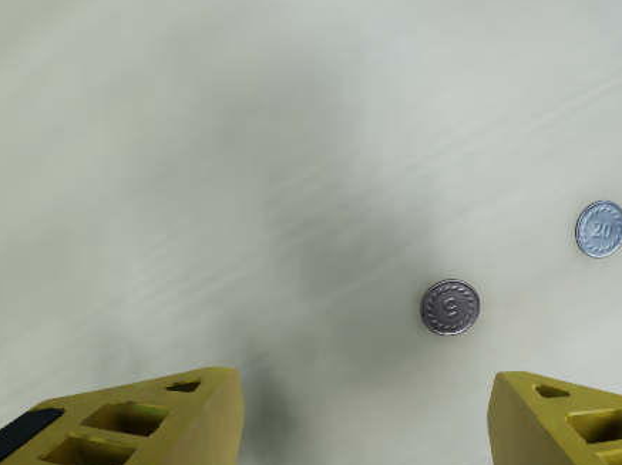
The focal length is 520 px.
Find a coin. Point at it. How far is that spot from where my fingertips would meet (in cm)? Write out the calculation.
Where the fingertips would meet: at (364, 393), depth ≈ 9.4 cm
Coin: at (441, 300), depth ≈ 20.0 cm
Ahead = object depth − fingertip depth = 20.0 − 9.4 = 10.6 cm
Right of the fingertips ≈ 3.1 cm
Down from the fingertips ≈ 0.3 cm
Total distance = √(ahead² + right² + down²) = √(10.6² + 3.1² + 0.3²) = 11.0 cm
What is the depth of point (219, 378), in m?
0.084
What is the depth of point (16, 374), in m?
0.207
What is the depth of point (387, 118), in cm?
18.9
